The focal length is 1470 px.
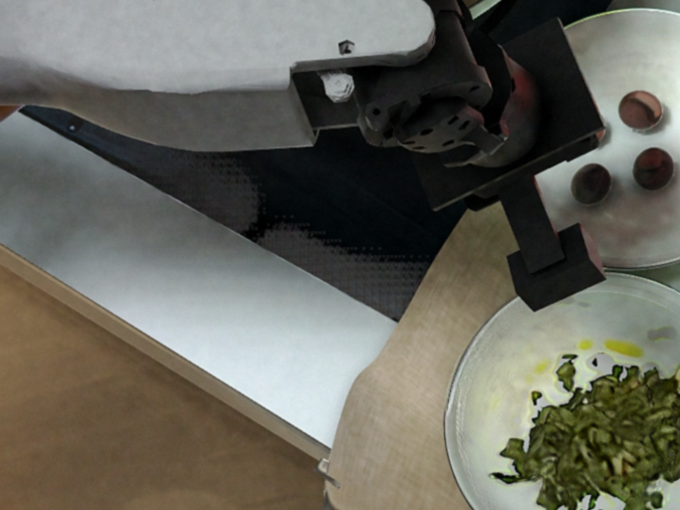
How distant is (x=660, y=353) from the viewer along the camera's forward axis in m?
0.877

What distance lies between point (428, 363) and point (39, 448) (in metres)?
1.046

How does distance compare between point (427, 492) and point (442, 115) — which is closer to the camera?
point (442, 115)

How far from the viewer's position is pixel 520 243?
2.435 ft

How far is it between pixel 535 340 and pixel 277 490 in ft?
2.998

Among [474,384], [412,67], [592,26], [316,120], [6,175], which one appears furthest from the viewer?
[6,175]

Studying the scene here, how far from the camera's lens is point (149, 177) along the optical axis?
101.4cm

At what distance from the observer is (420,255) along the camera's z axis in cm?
94.4

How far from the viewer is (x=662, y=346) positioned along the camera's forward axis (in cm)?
87.7

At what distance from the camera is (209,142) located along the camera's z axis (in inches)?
27.36

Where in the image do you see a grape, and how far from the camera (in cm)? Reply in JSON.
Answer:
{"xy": [644, 109], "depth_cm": 91.5}

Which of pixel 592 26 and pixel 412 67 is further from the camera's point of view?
pixel 592 26

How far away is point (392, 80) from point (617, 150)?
33.9cm

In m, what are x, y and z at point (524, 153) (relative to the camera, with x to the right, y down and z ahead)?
(0.096, -0.053, 0.761)

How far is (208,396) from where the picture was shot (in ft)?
5.979

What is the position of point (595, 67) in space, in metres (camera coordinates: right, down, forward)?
(0.167, -0.123, 0.953)

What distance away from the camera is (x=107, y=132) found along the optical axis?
103.5 centimetres

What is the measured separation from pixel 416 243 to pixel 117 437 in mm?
971
